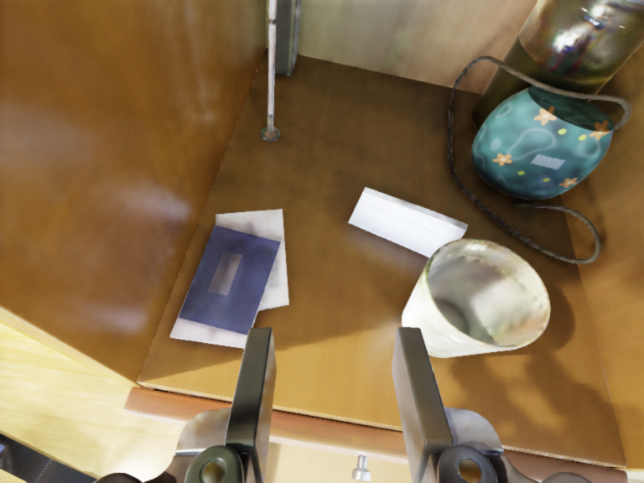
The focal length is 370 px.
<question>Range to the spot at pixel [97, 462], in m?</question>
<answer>1.11</answer>
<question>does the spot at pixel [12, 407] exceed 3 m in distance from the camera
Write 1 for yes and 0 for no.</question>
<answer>0</answer>
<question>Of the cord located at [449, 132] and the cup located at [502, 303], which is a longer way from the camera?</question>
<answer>cord</answer>
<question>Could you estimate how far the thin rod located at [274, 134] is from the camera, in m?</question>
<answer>0.36</answer>
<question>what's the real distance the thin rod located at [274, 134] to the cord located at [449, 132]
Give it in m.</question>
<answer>0.19</answer>
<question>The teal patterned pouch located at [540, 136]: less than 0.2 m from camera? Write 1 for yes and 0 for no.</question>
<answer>0</answer>
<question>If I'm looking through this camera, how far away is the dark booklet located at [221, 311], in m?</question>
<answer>0.26</answer>
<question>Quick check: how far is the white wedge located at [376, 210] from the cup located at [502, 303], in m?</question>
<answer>0.12</answer>
